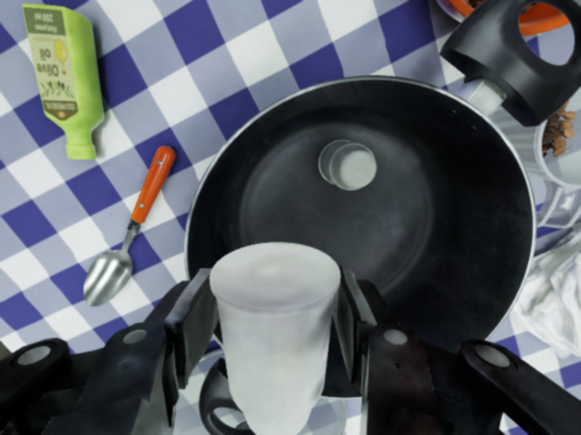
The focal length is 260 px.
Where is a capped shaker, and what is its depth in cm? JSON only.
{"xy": [340, 156], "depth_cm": 20.0}
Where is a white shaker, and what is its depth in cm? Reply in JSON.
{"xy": [265, 342], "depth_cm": 7.6}
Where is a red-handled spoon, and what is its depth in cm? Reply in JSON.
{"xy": [113, 272], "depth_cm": 29.4}
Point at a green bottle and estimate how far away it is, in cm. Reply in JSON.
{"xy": [66, 87], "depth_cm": 21.8}
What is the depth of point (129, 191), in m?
0.273
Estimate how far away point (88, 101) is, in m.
0.226
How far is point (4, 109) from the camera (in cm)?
25.0
